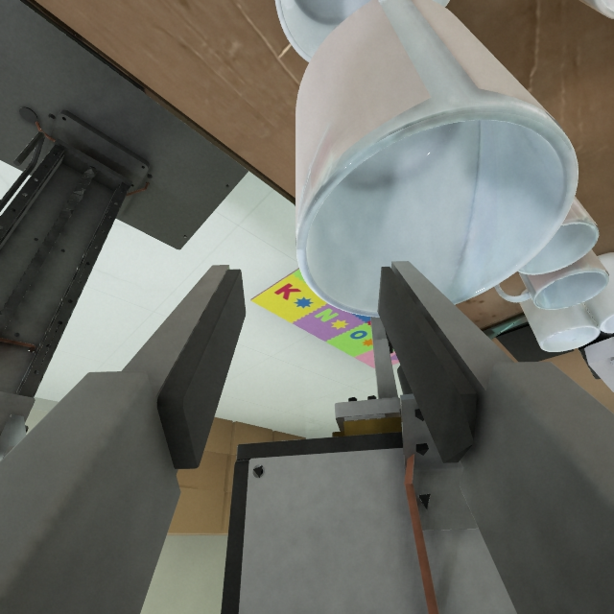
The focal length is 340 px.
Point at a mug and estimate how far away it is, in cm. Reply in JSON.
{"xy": [462, 174], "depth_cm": 15.6}
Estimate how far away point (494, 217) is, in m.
0.134
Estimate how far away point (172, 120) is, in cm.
65.8
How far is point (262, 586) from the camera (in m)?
0.106
